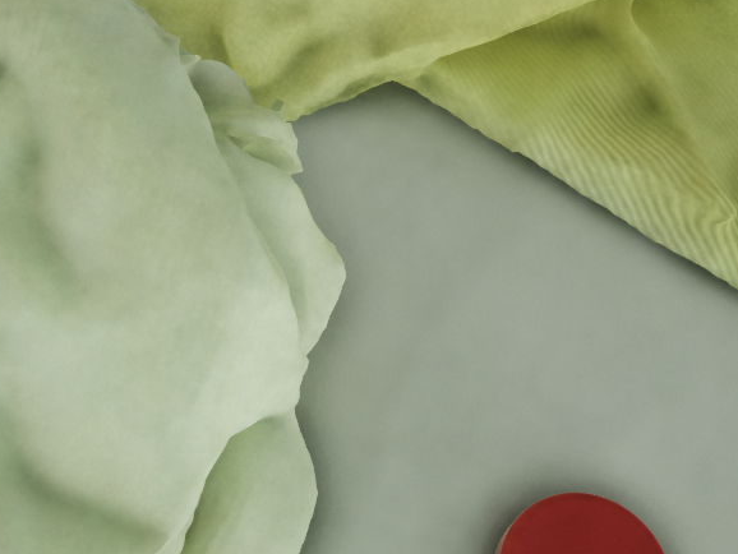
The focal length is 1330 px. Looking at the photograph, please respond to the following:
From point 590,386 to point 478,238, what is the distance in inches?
1.77

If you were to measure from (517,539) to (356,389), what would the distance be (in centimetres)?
5.0

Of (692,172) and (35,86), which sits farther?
(692,172)

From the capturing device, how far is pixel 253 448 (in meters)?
0.268

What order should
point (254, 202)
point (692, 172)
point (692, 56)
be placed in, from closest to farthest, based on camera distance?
point (254, 202) < point (692, 172) < point (692, 56)

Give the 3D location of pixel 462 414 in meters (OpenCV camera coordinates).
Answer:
(0.021, 0.031, 0.300)

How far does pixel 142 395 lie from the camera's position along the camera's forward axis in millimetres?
231

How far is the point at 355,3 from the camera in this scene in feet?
1.054

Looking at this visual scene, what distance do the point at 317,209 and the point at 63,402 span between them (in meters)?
0.101

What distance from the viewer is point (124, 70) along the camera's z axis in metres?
0.251

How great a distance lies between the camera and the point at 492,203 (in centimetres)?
33.0

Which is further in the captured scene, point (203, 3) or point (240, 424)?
point (203, 3)

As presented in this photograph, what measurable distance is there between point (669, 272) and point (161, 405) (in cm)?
15.0

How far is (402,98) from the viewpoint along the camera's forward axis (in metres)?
0.341

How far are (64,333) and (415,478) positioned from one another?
0.302 feet

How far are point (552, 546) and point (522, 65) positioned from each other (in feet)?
0.419

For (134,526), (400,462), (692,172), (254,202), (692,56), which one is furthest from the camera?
(692,56)

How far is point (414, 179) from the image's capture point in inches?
12.97

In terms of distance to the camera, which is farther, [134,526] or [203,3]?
[203,3]

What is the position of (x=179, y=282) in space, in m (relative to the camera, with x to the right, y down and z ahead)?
(-0.033, 0.001, 0.231)

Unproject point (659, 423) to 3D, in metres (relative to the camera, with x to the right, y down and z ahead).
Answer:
(0.067, 0.034, 0.308)

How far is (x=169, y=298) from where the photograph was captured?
0.231m

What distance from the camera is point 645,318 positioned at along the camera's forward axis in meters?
0.322
